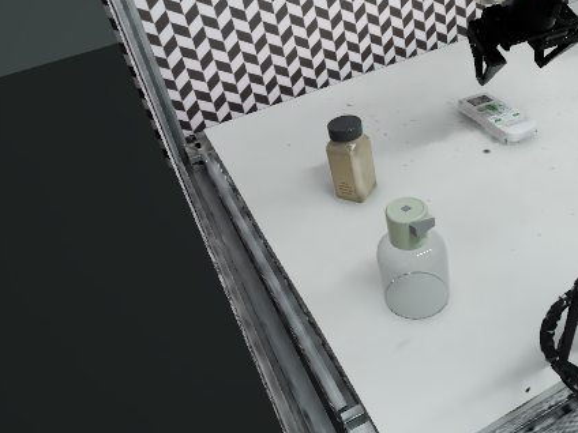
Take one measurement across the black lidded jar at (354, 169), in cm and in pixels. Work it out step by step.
Real size ≈ 5.7 cm
Opposite edges: (331, 173), (374, 166)
Size in the image = √((374 - 331)² + (173 - 166)²) = 44 px
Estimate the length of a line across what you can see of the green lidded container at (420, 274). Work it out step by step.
Real size ≈ 6.3 cm
Opposite edges: (380, 278), (448, 272)
Size in the image = √((448 - 380)² + (278 - 272)²) = 68 px
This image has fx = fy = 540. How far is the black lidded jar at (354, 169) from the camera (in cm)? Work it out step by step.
Depth = focal length · real size / size in the image = 540 · 5.7 / 44 = 70.0 cm
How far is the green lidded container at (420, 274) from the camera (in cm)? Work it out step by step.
Depth = focal length · real size / size in the image = 540 · 6.3 / 68 = 50.0 cm
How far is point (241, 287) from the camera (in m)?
0.686
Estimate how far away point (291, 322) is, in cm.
56.9
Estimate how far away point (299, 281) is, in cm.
59.4
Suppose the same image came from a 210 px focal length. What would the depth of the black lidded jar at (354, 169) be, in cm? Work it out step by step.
Depth = focal length · real size / size in the image = 210 · 5.7 / 44 = 27.2 cm
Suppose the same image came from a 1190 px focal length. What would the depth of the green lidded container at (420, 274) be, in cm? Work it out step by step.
Depth = focal length · real size / size in the image = 1190 · 6.3 / 68 = 110.2 cm
